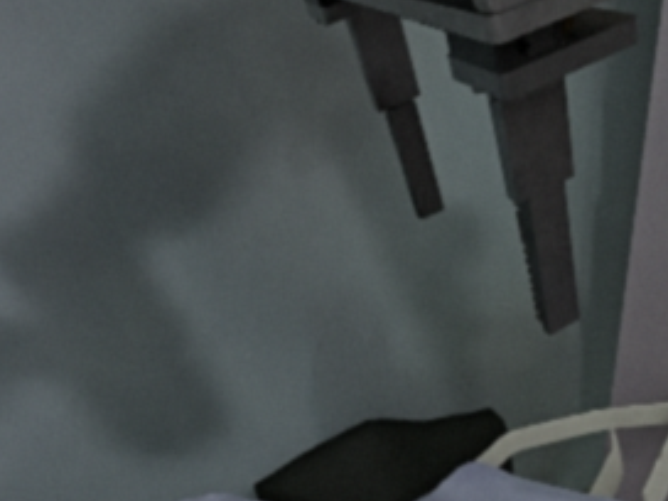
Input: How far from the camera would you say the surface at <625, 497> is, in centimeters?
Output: 50.1 centimeters or so.
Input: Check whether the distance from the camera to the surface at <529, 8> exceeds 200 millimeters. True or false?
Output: False
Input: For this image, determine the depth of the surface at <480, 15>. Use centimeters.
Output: Around 11.8 centimeters.
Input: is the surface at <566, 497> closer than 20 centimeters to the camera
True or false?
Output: False
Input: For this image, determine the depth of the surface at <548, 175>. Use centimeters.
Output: The surface at <548, 175> sits about 16.6 centimeters away.
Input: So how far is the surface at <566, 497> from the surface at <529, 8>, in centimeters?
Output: ~31.7 centimeters
